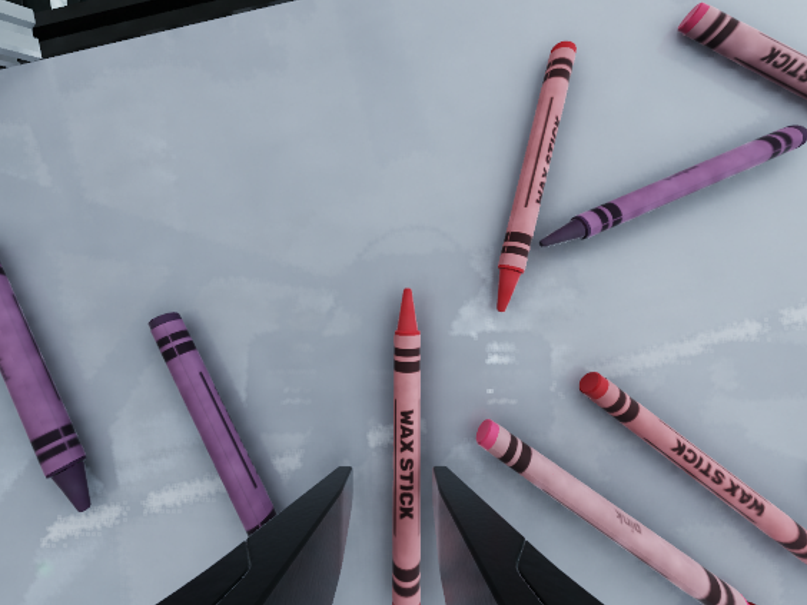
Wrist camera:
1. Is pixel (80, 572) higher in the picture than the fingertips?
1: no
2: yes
1
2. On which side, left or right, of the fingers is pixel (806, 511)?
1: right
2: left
1
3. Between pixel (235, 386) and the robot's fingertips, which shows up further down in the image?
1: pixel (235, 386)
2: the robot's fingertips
2
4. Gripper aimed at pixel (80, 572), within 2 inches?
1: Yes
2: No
2
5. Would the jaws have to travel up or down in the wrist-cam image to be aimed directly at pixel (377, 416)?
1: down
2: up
2
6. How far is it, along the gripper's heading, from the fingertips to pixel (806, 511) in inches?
0.3 inches
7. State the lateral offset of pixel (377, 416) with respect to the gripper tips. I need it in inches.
left by 0.2 inches
